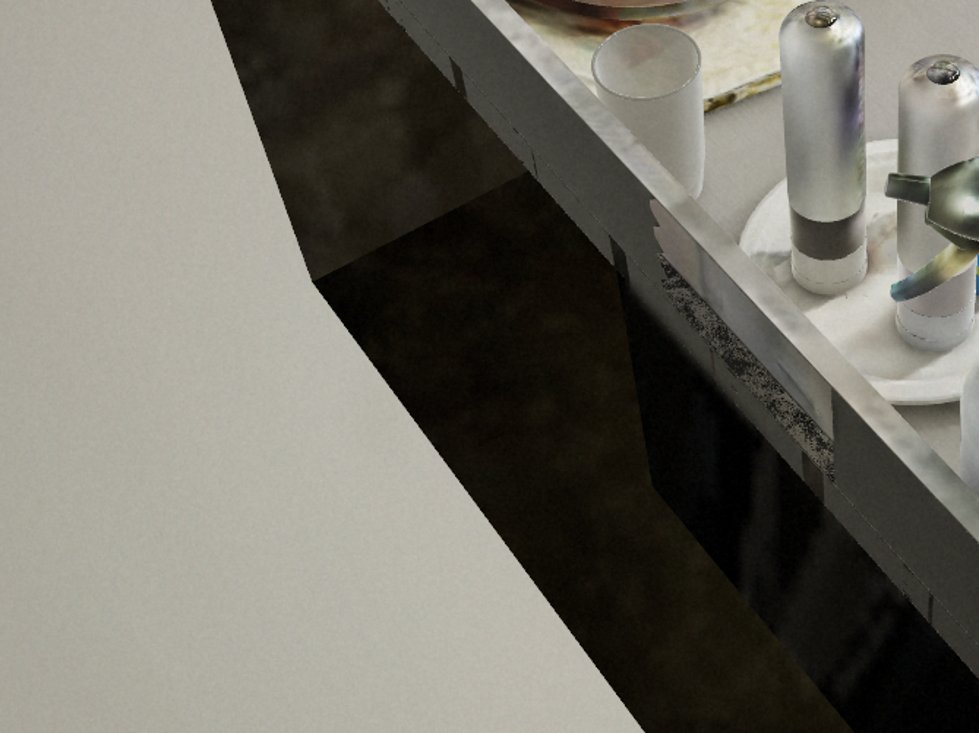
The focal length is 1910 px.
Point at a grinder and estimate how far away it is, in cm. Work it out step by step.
Pixel: (818, 262)
Edge pixels: (791, 249), (866, 245)
Size in the image = sqrt((866 - 791)**2 + (249 - 245)**2) = 75 px
Actual size ~ 4.8 cm
Distance = focal length * actual size / size in the image = 1910 * 4.8 / 75 = 122.2 cm
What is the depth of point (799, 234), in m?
1.219
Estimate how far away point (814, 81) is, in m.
1.103
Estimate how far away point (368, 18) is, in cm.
229.1
